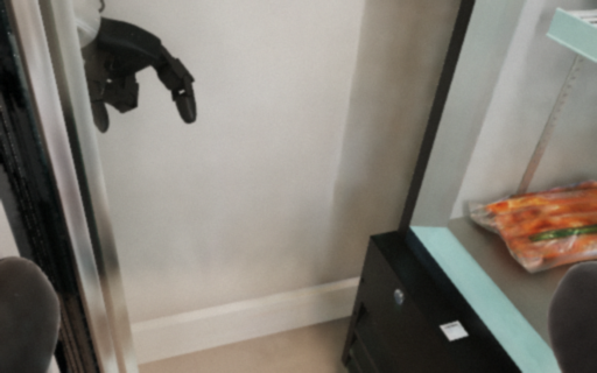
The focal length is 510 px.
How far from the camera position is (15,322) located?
0.09m

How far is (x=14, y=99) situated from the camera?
0.29m

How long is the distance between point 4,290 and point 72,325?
0.36m

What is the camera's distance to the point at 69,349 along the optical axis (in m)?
0.44

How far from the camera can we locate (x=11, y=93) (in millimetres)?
288

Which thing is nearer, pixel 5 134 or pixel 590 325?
pixel 590 325

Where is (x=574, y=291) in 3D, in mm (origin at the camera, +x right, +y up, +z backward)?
(53, -20, -98)

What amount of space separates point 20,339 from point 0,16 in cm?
22.7

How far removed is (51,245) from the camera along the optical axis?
0.36m

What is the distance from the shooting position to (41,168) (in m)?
0.32

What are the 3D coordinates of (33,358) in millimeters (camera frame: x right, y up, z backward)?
(-48, -31, -92)

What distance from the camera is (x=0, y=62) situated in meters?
0.28

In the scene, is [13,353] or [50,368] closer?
[13,353]

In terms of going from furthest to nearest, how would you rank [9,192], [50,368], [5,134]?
[50,368]
[9,192]
[5,134]

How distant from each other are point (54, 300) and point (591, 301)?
0.10 metres

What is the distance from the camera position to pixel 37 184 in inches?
12.86

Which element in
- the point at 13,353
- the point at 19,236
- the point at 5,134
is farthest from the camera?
the point at 19,236

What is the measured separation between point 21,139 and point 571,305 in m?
0.31

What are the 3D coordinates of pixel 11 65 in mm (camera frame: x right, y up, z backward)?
(-155, 65, -275)

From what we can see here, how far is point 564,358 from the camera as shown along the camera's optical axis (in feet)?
0.31

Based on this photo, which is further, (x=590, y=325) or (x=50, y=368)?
(x=50, y=368)

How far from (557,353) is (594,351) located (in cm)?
1.2

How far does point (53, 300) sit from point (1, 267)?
0.01 m
